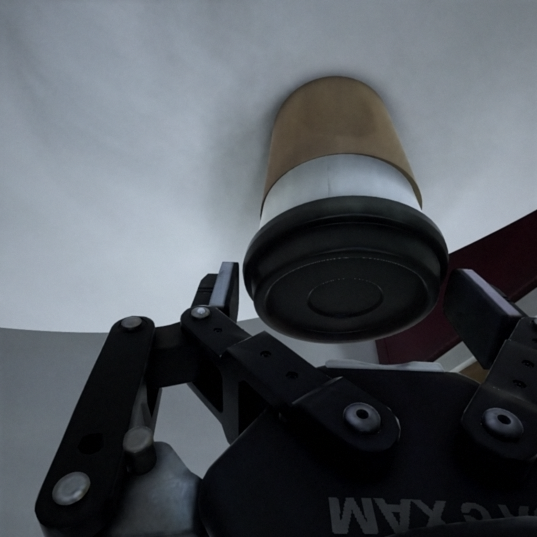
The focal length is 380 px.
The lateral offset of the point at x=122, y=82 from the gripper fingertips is 10.2 cm to the left.
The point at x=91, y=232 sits 19.2 cm from the gripper's fingertips.
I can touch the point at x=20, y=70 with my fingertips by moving 14.9 cm to the left, 8.1 cm up and 4.8 cm forward.
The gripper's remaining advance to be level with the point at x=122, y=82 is 5.1 cm.
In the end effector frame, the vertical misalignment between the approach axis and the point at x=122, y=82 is 7.6 cm up.
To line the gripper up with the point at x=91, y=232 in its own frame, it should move 16.0 cm to the left and 2.1 cm down.
